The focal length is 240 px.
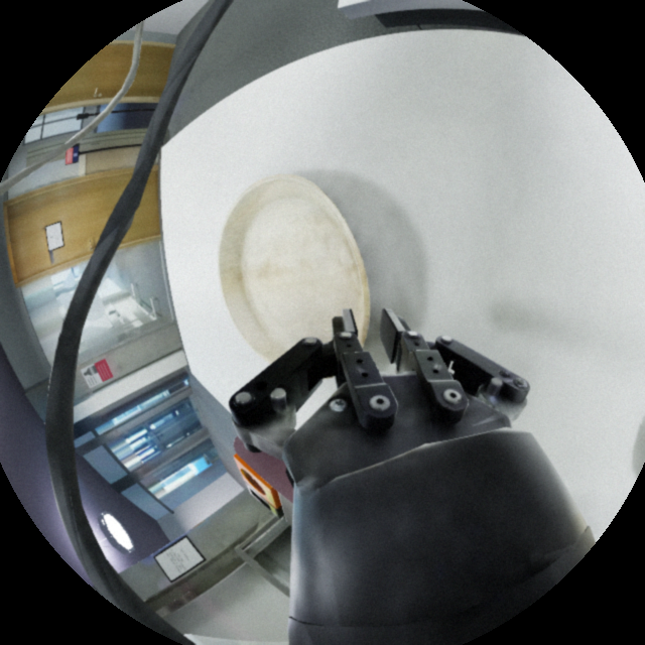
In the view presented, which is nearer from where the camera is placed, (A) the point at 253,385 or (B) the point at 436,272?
(A) the point at 253,385

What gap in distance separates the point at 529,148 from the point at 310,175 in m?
0.21

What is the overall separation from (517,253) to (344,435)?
0.18m

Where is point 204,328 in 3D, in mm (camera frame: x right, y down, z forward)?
(-285, 13, 535)

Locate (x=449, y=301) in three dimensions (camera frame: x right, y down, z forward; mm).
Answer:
(108, -17, 185)

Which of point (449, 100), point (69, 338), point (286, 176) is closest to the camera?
point (69, 338)

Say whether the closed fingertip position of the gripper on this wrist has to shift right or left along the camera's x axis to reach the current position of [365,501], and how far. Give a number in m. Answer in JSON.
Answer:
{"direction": "left", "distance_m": 0.023}

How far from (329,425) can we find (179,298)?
0.67 meters

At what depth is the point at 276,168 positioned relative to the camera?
24.5cm

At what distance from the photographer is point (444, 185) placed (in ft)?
0.50

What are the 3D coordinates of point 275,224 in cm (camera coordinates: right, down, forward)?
(-5.7, -11.9, 27.3)

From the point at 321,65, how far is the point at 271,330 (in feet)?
1.16

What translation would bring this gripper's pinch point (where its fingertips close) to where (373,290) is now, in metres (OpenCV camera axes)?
(0.019, -0.030, 0.060)

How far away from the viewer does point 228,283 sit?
1.124 ft

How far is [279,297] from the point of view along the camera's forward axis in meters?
0.31

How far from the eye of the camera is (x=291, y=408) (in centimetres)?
8.7

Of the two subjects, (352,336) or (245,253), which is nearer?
(352,336)

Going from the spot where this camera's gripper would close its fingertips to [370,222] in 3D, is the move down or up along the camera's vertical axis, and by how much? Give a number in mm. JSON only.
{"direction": "up", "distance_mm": 90}

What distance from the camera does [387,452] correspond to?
62mm

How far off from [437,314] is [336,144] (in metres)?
0.19

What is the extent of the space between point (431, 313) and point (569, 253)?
134mm

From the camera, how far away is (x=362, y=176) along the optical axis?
0.627 ft

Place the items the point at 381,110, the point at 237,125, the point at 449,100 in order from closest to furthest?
the point at 449,100, the point at 381,110, the point at 237,125

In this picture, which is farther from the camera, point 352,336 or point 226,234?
point 226,234

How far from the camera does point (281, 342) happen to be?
0.34 m

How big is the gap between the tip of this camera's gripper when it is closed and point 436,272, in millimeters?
78

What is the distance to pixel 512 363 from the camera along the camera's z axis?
0.532 ft
